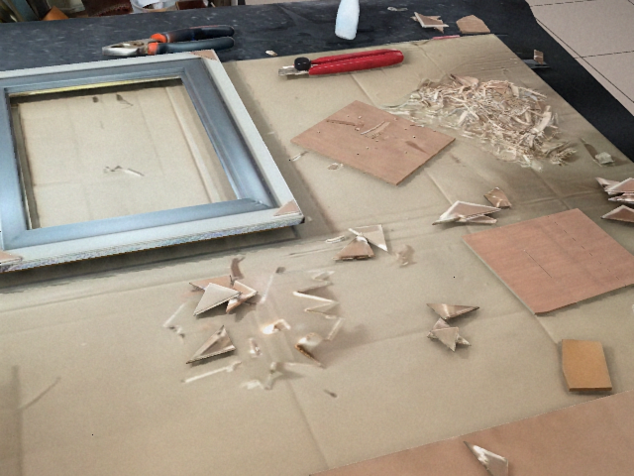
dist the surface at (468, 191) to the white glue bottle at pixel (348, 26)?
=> 387 mm
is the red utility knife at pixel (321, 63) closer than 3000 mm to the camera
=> Yes
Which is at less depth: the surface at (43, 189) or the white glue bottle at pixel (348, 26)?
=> The surface at (43, 189)
